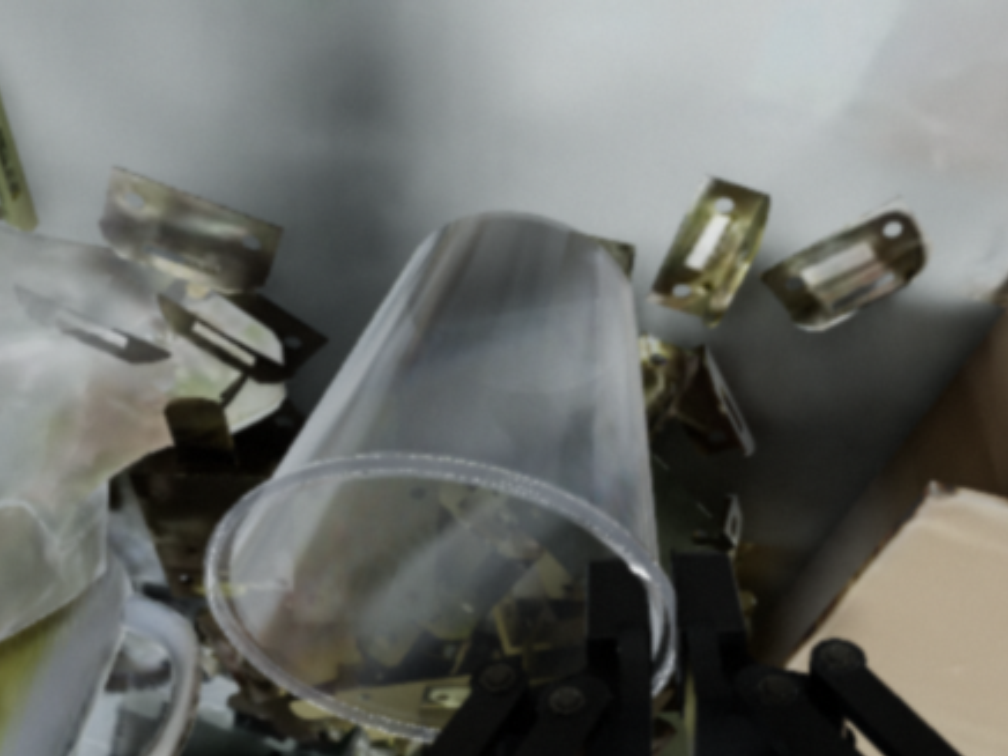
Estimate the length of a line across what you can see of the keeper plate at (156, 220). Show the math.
Real size ≈ 2.0 cm
Edges: (170, 274), (199, 196)
Size in the image = √((199 − 170)² + (274 − 196)²) = 83 px
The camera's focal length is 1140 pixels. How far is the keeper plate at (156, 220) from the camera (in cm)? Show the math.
Distance from the camera = focal length × real size ÷ size in the image = 1140 × 2.0 ÷ 83 = 27.5 cm
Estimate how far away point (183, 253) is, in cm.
27.8
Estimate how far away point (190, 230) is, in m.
0.277
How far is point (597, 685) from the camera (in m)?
0.145
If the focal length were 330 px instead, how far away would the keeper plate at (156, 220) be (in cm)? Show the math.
Distance from the camera = focal length × real size ÷ size in the image = 330 × 2.0 ÷ 83 = 8.0 cm
